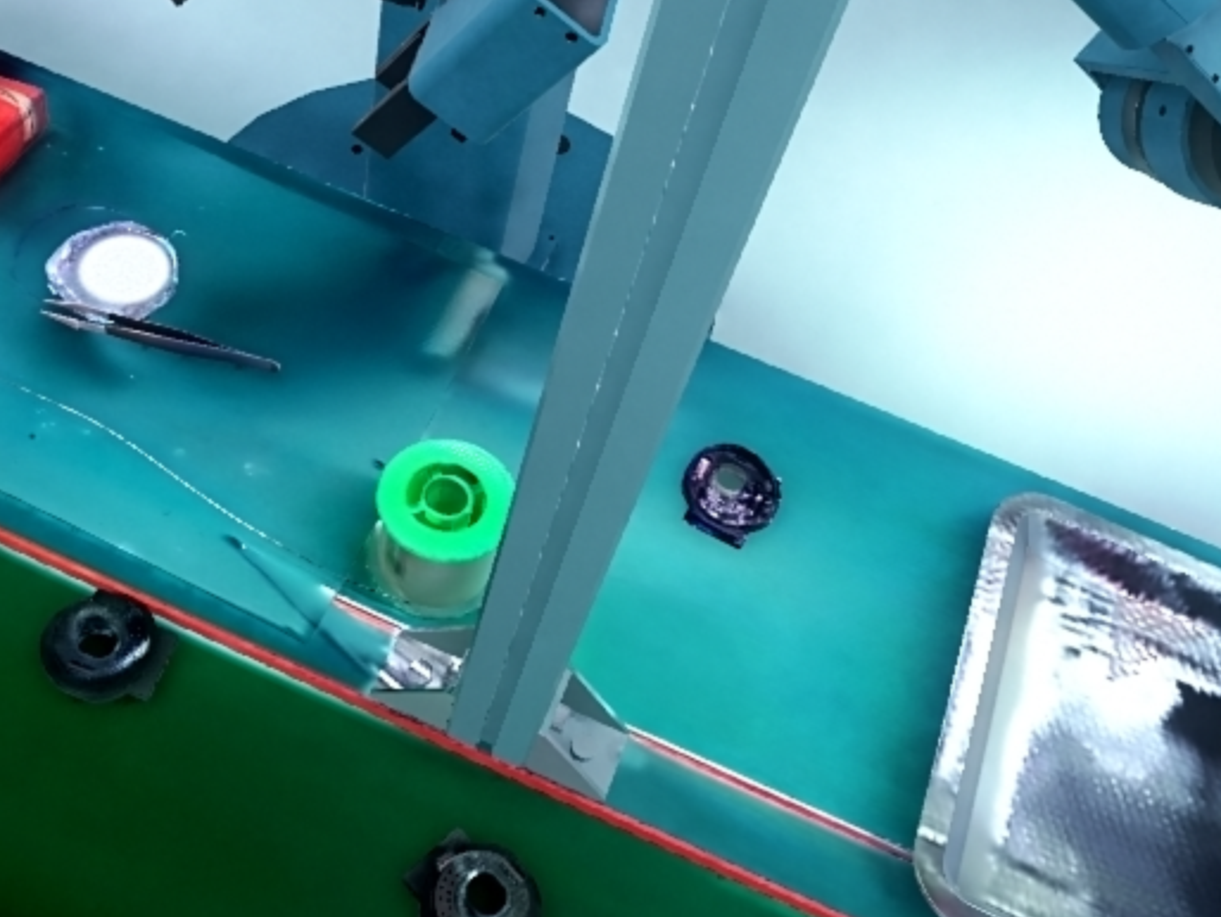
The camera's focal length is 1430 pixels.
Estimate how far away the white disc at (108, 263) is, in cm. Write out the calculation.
Physical span ≈ 6.8 cm
Endpoints: (57, 251), (178, 281)
Apparent span = √((178 - 57)² + (281 - 251)²) = 125 px
Depth = focal length · physical span / apparent span = 1430 · 6.8 / 125 = 77.8 cm
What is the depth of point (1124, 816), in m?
0.66
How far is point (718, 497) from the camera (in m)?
0.73
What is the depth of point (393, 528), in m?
0.64
